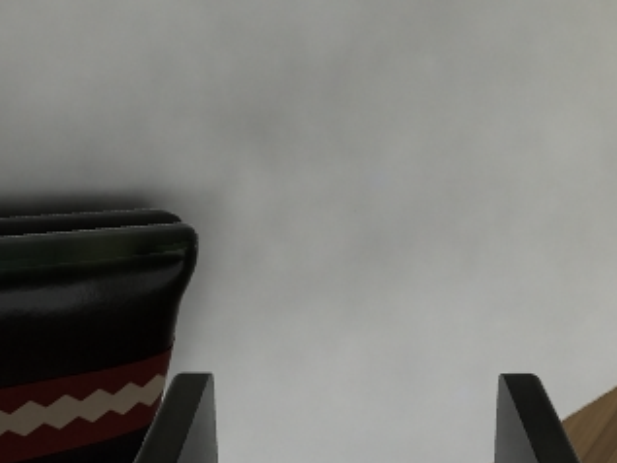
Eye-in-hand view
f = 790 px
Pixel x=567, y=339 appears at a camera distance of 44.1 cm.
Pixel x=154, y=386 appears at a camera distance of 22.7 cm.
Pixel x=277, y=368 appears at a camera distance of 29.8 cm.
Pixel x=267, y=366 appears at a camera distance of 29.5 cm.
